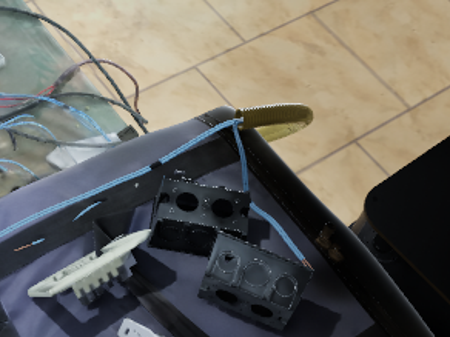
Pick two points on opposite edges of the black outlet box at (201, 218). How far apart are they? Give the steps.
Physical size ≈ 10.0 cm
Edges: (152, 210), (247, 227)
Size in the image = √((247 - 152)² + (227 - 210)²) = 97 px
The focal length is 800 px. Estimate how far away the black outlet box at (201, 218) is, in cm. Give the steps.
Depth = focal length × physical size / size in the image = 800 × 10.0 / 97 = 82.5 cm
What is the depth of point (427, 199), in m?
1.76
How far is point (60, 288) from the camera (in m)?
0.70
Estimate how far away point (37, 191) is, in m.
0.83
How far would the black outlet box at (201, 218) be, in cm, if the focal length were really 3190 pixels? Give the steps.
Depth = focal length × physical size / size in the image = 3190 × 10.0 / 97 = 328.9 cm
